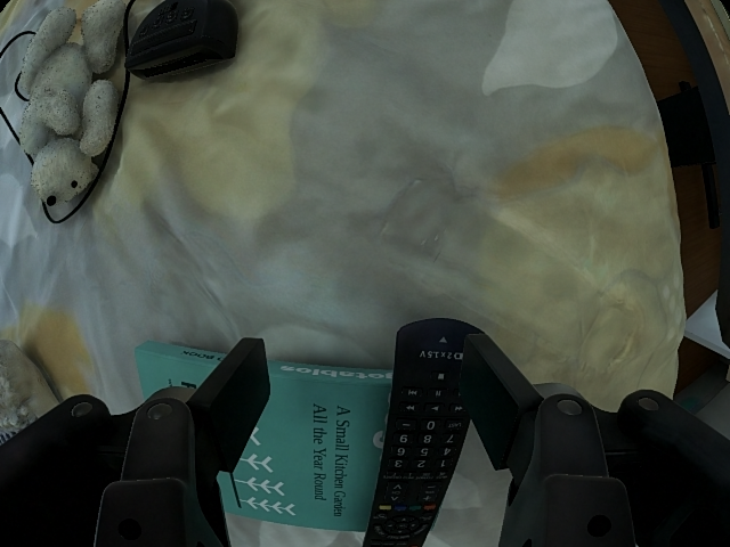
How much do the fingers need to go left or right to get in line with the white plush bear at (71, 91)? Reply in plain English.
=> To line the gripper up with the white plush bear, it needs to move 24.9 cm to the left.
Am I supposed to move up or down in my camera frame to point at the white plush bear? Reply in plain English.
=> In the camera picture, the vertical way to aim at the white plush bear is up.
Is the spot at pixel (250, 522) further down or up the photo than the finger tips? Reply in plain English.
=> In the photo, the spot at pixel (250, 522) appears further down.
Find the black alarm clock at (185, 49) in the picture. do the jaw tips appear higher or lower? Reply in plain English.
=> In the picture, the jaw tips appear lower than the black alarm clock at (185, 49).
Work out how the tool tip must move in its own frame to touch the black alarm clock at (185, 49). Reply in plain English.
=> In the gripper's frame, the offset from the fingertips to the black alarm clock at (185, 49) is 12.5 cm to the left, 16.7 cm up and 9.3 cm forward.
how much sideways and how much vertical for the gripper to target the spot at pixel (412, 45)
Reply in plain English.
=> In the plane perpendicular to the gripper's axis, the tool must move to align with the spot at pixel (412, 45) by 3.2 cm to the right and 16.1 cm up.
